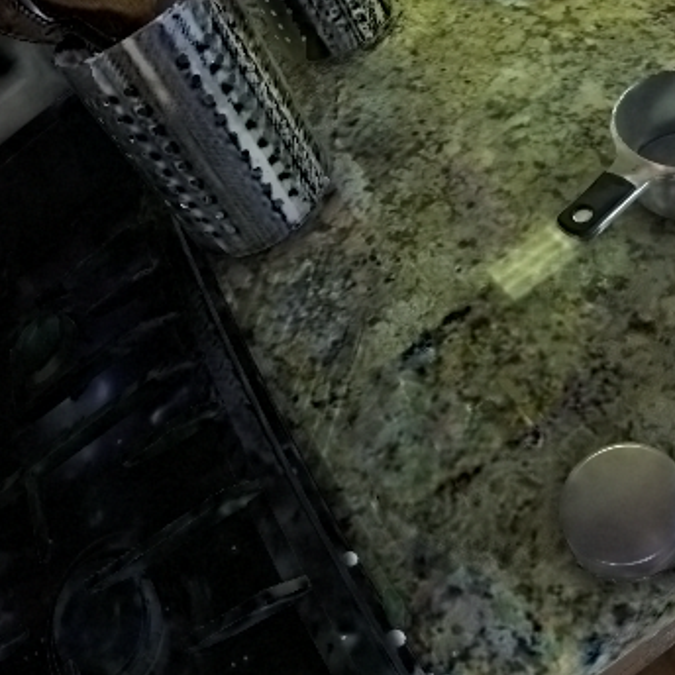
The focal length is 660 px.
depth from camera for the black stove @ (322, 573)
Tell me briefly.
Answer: Roughly 11.3 inches.
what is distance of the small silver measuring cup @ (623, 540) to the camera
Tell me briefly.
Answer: Close to 9.1 inches.
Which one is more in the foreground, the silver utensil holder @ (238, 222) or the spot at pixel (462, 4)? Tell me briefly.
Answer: Looks like the silver utensil holder @ (238, 222).
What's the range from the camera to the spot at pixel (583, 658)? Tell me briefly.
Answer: Approximately 9.4 inches.
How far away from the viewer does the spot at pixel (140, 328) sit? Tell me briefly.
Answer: 16.4 inches.
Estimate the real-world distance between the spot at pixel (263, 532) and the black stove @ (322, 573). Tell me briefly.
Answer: Somewhere around 1.6 inches.
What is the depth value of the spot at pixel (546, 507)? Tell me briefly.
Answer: Somewhere near 11.0 inches.
